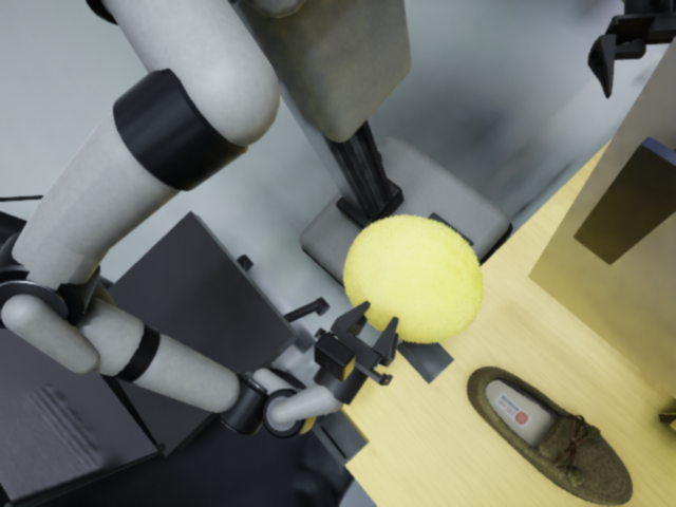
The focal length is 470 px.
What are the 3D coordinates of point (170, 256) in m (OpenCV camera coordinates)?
(-0.446, 0.007, 1.256)

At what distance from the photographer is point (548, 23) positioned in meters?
1.66

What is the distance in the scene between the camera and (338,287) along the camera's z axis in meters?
1.60

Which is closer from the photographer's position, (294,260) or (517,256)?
(517,256)

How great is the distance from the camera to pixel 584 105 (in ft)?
5.12

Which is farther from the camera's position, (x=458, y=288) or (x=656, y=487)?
(x=656, y=487)

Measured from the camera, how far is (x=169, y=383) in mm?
527

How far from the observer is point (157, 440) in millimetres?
1132

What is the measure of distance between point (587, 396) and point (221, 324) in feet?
2.66

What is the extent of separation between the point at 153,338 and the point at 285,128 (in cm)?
141.1

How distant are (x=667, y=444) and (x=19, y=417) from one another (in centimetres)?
112.4

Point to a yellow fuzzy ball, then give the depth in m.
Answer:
[428, 283], 0.554 m

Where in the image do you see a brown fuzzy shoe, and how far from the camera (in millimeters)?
[532,434], 676 millimeters

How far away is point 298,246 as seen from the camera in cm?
167.3

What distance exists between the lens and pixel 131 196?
14.41 inches

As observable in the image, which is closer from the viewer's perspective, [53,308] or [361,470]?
[53,308]

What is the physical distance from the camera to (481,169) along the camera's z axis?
158.7 centimetres

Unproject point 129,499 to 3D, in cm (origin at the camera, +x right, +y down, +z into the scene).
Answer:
(-53.1, 62.5, 120.0)

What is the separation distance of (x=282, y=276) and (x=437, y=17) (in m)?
1.13
